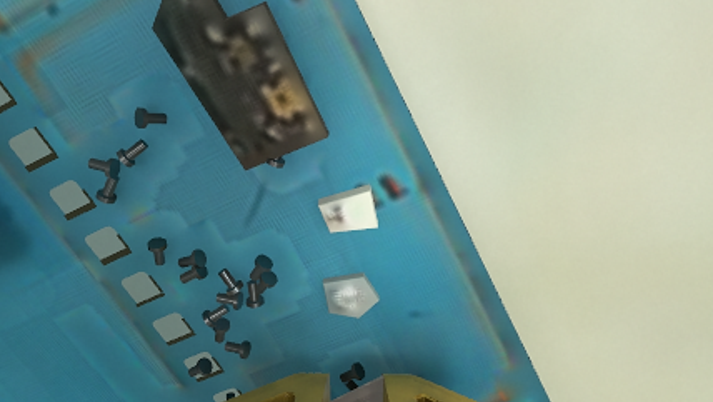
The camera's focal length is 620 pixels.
> What's the distance to the small black circuit board near (234, 54) from the camera position?
7.5 cm.
> Give me the direct distance from the spot at (337, 376) to the small black circuit board near (234, 54).
5.5 cm.
> How far away does the spot at (189, 244) sit from the point where this was shot?
9.1 cm.
> How much distance separates the camera from the spot at (337, 376)?
10.2 cm.
> Give the depth of the spot at (187, 301) relative to the camera.
9.5 cm.
